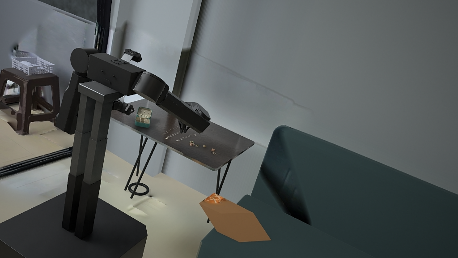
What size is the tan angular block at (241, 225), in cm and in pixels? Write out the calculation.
Real size ≈ 48.4 cm
Edge pixels: (199, 203), (269, 240)
Apparent size = √((269 - 199)² + (240 - 203)²) = 79 px
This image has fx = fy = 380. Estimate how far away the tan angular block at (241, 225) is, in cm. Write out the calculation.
Depth = focal length · real size / apparent size = 380 · 48.4 / 79 = 232.8 cm
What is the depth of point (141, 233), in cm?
218.4
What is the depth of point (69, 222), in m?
2.016
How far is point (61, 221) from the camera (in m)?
2.094
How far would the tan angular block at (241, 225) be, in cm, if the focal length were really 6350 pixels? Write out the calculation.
Depth = focal length · real size / apparent size = 6350 · 48.4 / 79 = 3890.4 cm
